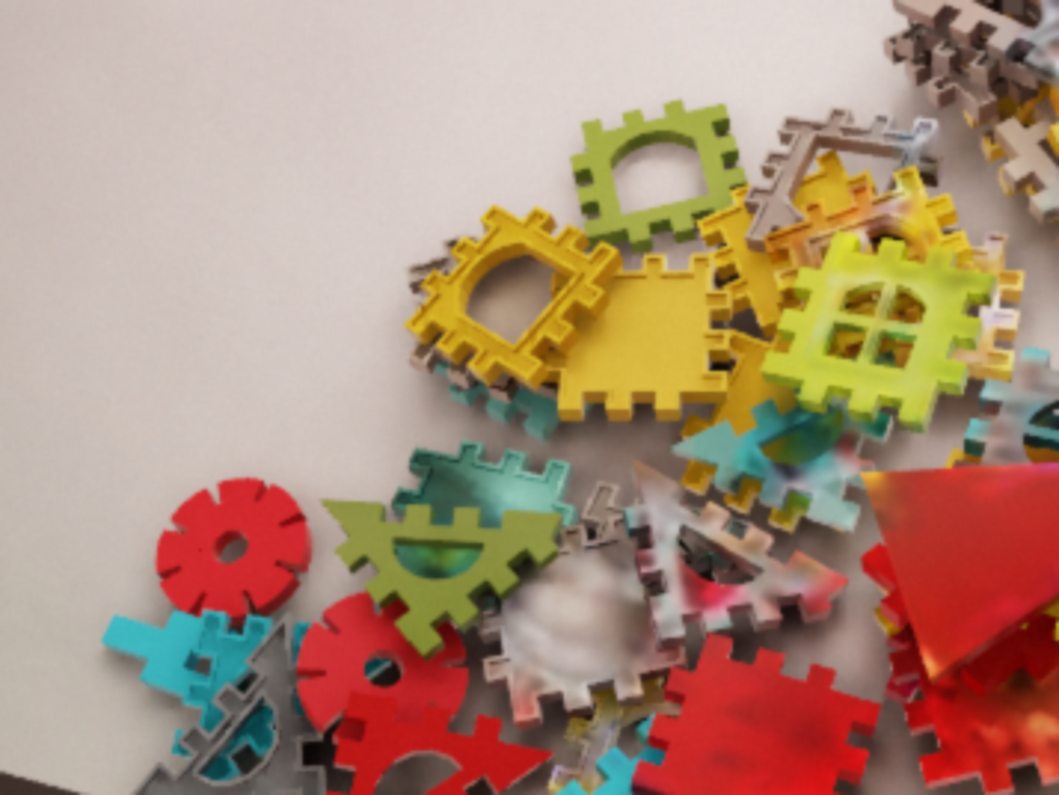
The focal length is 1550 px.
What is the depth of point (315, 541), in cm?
43.8
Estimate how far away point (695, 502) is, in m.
0.425
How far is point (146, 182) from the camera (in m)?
0.516
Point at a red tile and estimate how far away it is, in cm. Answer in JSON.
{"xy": [716, 757], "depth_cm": 36.8}
